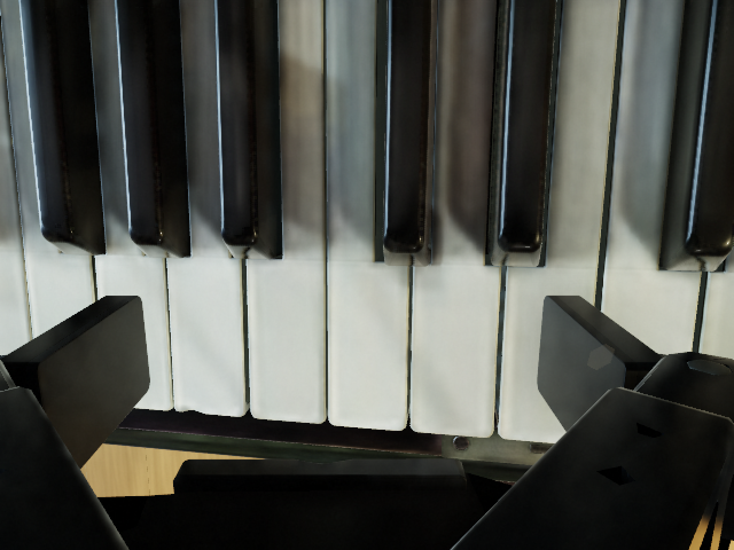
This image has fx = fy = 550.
I need to know which is nearer the camera, the surface at column 571, row 151 or the surface at column 305, row 478. The surface at column 305, row 478
I need to know which is nearer the camera, the surface at column 561, row 479 or the surface at column 665, row 79. The surface at column 561, row 479
Compute the norm of the vector from the surface at column 305, row 478 to the surface at column 561, row 479. Use millimetres. ~24mm
How far is it from the surface at column 571, row 151 over to the surface at column 304, row 229, in millimetres? ~71mm
the depth at the surface at column 304, row 229, in millimetres? ~149mm
